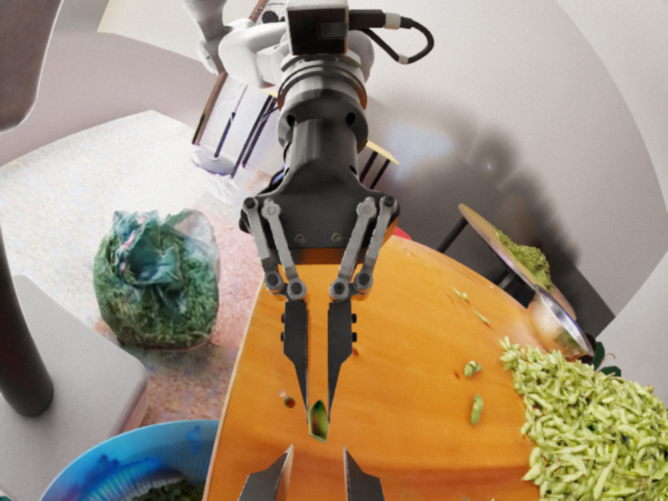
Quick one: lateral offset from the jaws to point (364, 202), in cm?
Right by 2.4 cm.
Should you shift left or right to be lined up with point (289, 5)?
Left.
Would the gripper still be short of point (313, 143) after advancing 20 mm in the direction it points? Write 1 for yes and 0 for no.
1
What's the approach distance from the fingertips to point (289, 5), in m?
0.007 m.
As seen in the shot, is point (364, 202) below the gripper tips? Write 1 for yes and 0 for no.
0.
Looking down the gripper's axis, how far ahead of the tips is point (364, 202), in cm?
3.5 cm.
